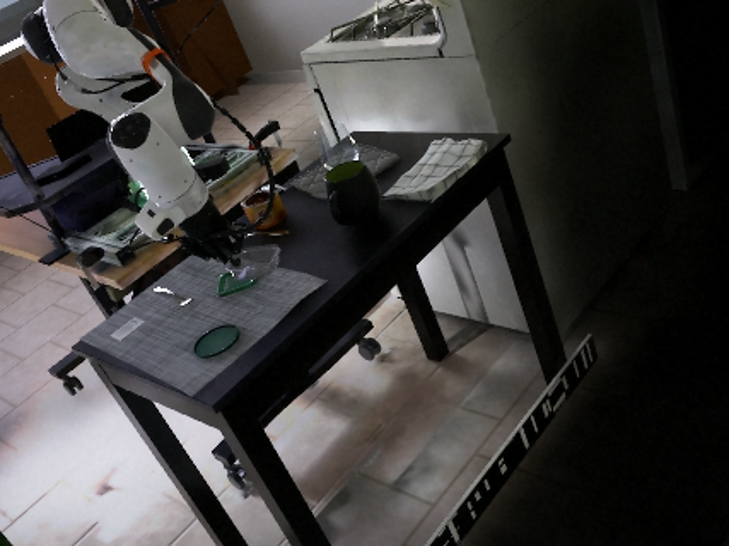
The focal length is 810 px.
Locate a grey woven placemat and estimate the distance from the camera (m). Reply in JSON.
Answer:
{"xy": [127, 335], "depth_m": 1.627}

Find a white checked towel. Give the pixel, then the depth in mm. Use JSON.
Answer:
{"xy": [451, 154], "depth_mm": 1745}

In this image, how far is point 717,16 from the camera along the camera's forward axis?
102.45 inches

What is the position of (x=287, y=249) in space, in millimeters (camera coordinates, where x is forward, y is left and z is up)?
(1697, 159, 48)

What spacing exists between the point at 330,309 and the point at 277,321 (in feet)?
0.330

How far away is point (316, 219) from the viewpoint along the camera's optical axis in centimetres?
177.2

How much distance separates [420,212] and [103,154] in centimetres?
107.7

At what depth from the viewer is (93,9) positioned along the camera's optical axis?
1.474 m

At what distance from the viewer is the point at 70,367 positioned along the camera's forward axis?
117.78 inches

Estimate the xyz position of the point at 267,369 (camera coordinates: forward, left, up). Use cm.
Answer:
(141.1, 16.8, -16.6)

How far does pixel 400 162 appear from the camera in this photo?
186.5 centimetres

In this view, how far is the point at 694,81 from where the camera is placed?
2.557 meters

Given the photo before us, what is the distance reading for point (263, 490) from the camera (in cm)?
146.7

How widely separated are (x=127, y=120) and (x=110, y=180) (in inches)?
40.39

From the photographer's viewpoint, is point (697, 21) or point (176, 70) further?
point (697, 21)

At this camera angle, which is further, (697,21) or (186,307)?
(697,21)

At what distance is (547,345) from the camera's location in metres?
2.049

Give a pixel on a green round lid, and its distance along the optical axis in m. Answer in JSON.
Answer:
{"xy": [221, 336], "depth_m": 1.489}

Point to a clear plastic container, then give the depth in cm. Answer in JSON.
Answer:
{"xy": [256, 258], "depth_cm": 157.1}

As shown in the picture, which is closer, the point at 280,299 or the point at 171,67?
the point at 171,67

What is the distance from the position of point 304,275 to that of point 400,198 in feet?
0.900

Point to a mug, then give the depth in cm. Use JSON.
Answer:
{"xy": [357, 178], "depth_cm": 161.6}
